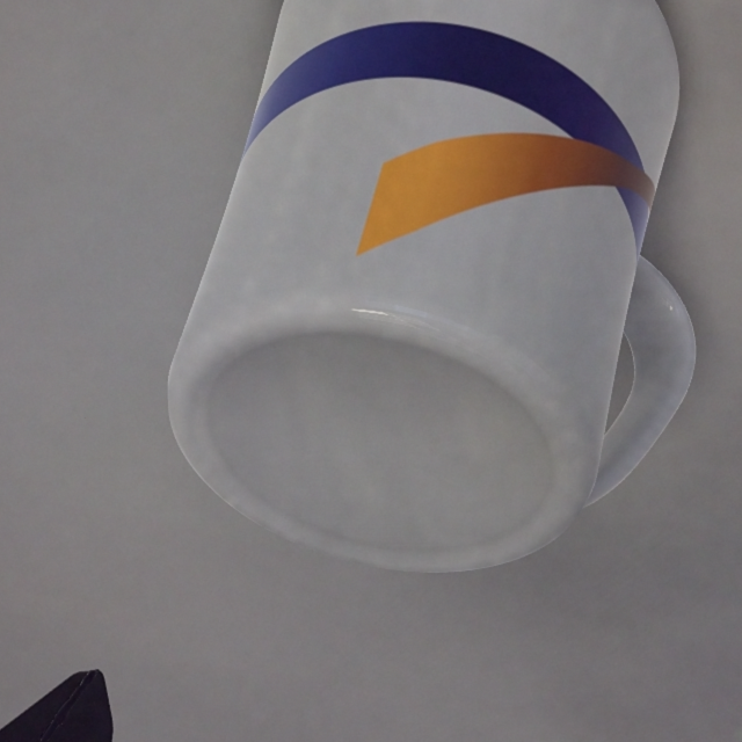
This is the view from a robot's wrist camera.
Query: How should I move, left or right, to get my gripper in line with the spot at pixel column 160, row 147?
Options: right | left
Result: left
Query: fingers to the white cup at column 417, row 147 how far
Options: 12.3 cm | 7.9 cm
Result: 7.9 cm
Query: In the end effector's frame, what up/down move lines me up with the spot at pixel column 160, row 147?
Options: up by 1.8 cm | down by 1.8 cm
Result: up by 1.8 cm
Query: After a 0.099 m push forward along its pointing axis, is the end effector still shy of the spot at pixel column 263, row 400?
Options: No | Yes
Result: No
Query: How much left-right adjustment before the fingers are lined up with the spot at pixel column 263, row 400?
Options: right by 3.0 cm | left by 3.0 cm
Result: left by 3.0 cm
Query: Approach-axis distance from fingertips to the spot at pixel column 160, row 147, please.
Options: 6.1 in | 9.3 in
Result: 6.1 in
